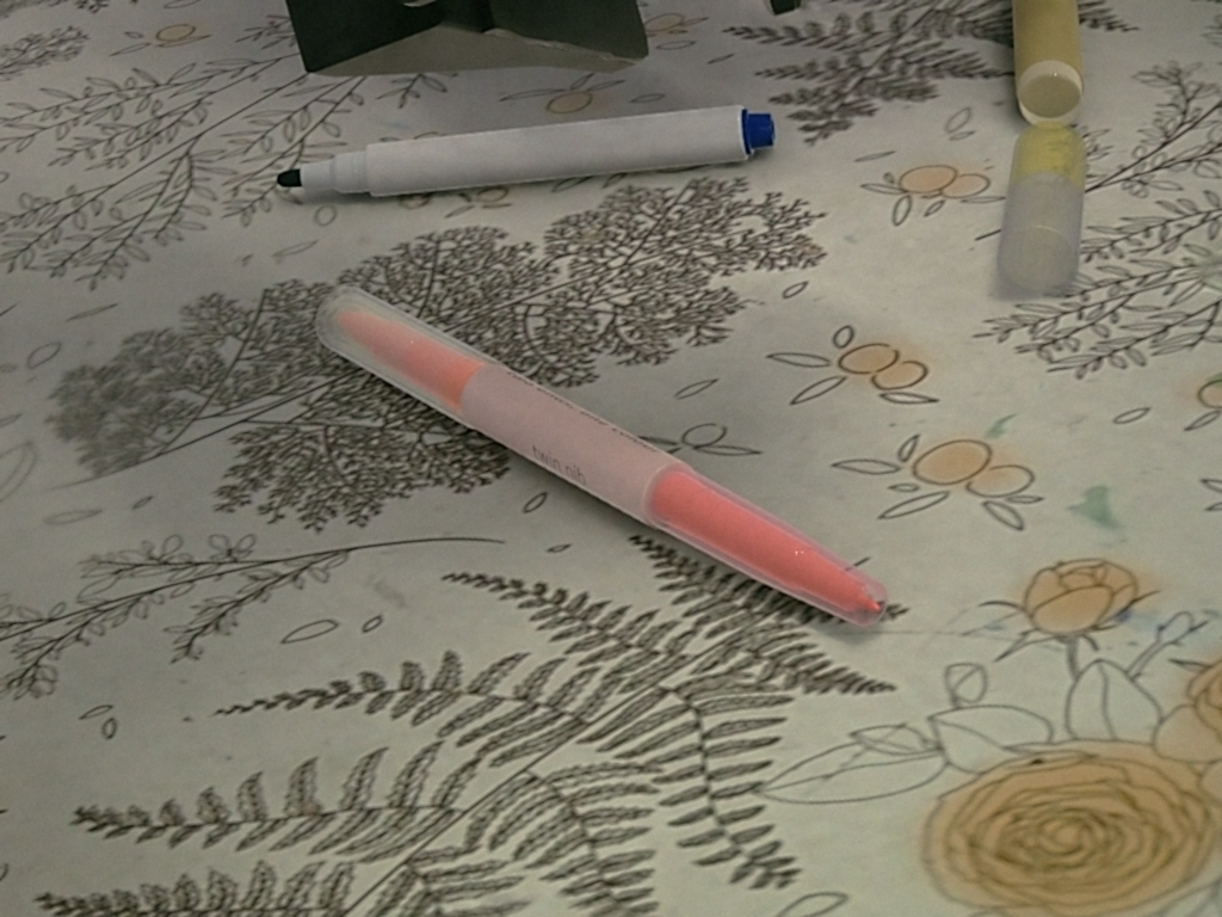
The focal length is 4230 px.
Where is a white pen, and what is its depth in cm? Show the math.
Location: (464, 157)
Edge pixels: (275, 179), (774, 129)
Apparent size = √((774 - 275)² + (179 - 129)²) = 501 px
Real size ≈ 8.9 cm
Depth = focal length × real size / apparent size = 4230 × 8.9 / 501 = 75.1 cm
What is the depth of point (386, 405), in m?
0.68
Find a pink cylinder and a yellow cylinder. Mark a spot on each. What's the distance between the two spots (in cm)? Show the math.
Pink cylinder: at (434, 356), depth ≈ 67.1 cm
Yellow cylinder: at (1036, 167), depth ≈ 69.1 cm
Gap across the image ≈ 10.2 cm
Depth gap = 69.1 - 67.1 = 2.0 cm
Distance = √(gap across the image² + depth gap²) = √(10.2² + 2.0²) = 10.4 cm
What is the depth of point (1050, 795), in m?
0.56
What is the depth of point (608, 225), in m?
0.73
